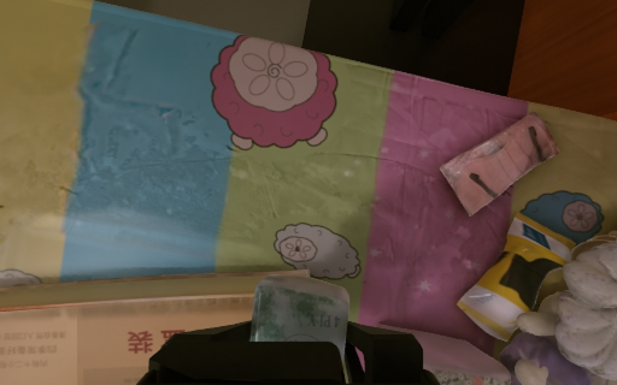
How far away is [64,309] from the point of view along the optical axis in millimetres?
233

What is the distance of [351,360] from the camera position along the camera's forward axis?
0.159m

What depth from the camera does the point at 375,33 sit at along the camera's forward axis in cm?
77.0

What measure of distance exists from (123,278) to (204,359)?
180 millimetres

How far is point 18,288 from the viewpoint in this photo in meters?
0.231

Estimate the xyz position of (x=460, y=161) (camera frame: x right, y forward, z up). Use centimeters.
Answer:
(13.1, 23.6, 2.6)

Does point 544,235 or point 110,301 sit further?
point 544,235

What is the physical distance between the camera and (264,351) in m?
0.104

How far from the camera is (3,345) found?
0.231 m

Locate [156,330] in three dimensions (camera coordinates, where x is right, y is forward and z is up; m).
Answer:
(-0.131, 0.236, -0.119)

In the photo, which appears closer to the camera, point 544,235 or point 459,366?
point 459,366

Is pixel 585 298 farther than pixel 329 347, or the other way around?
pixel 585 298

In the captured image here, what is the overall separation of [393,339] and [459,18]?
0.956 meters

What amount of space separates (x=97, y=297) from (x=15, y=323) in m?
0.096

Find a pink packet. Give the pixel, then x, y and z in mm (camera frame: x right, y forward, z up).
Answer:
(489, 164), at (155, 234, 24)

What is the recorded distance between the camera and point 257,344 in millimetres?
107

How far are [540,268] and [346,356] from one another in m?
0.191

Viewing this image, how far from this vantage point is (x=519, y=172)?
23.7 cm
